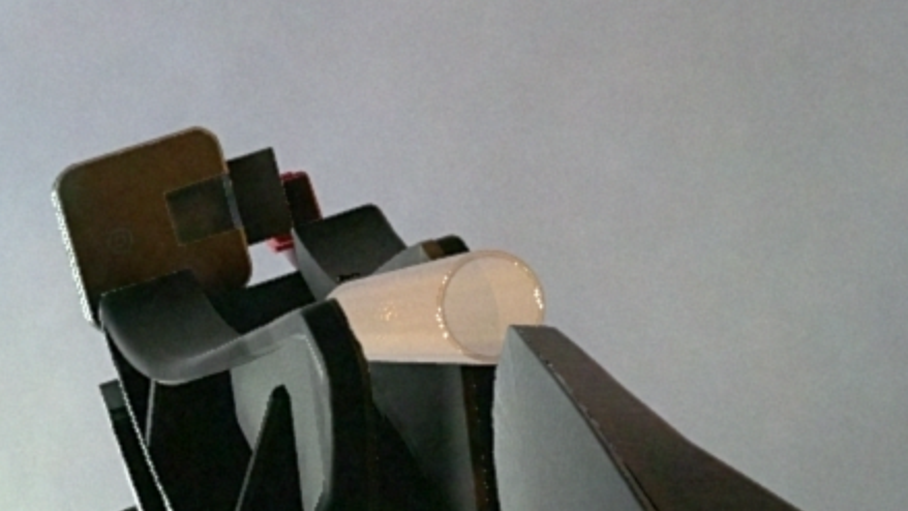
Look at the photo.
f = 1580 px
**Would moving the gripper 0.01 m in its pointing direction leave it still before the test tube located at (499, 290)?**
yes

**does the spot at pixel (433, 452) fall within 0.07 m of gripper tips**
no

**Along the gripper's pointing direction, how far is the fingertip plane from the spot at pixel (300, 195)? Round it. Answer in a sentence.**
Only counting the approach direction, the spot at pixel (300, 195) is forward of the fingertip plane by 0.16 m.

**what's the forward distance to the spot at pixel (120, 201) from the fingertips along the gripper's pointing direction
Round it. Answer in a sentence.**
Moving straight along its axis, the tool tip reaches the level of the spot at pixel (120, 201) after 0.14 m.

